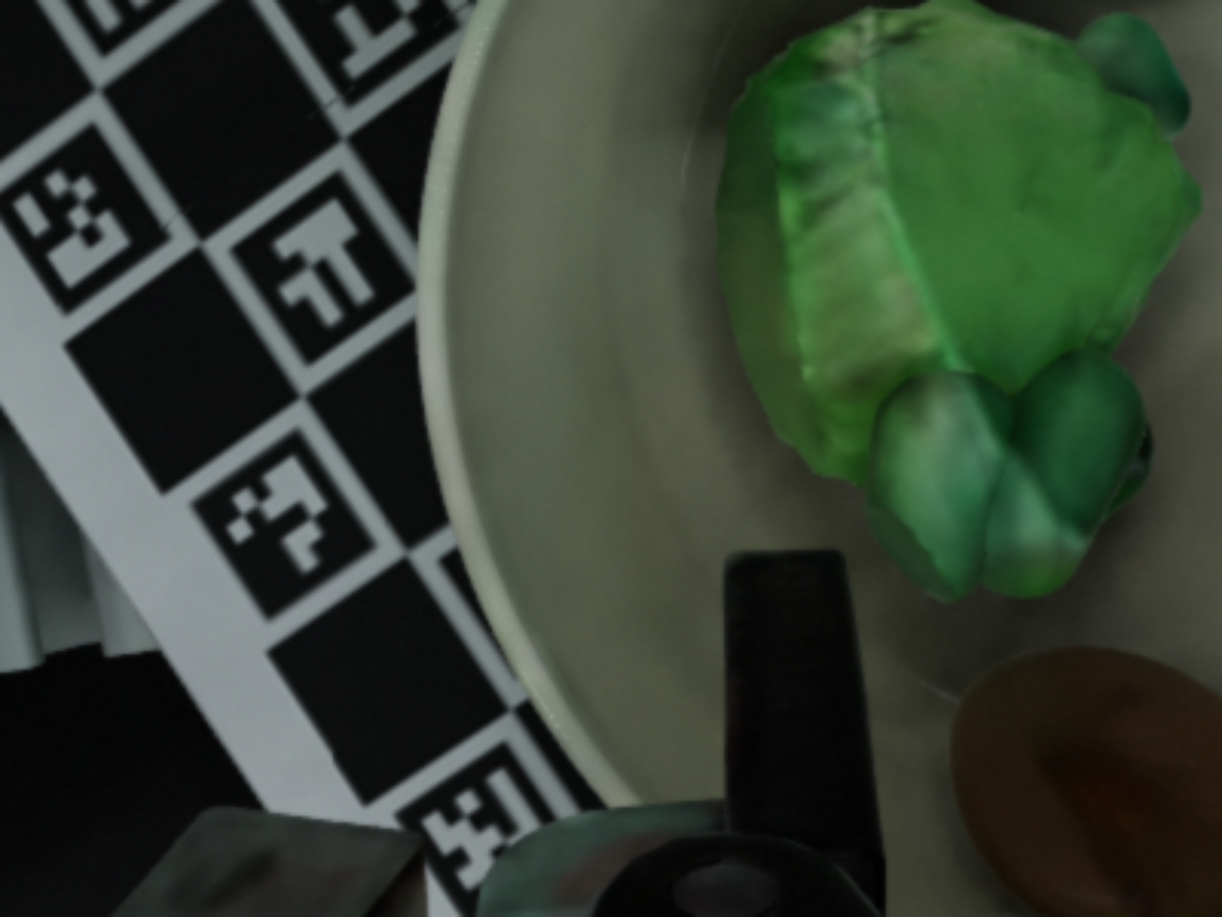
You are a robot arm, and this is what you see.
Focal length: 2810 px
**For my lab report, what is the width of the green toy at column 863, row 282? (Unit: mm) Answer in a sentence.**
Width-wise, the green toy at column 863, row 282 comes in at 40 mm.

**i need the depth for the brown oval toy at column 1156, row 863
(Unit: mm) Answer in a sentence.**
Measured from the camera, the brown oval toy at column 1156, row 863 is 246 mm away.

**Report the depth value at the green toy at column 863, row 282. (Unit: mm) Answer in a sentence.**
Seen from the camera, the green toy at column 863, row 282 lies at a depth of 253 mm.

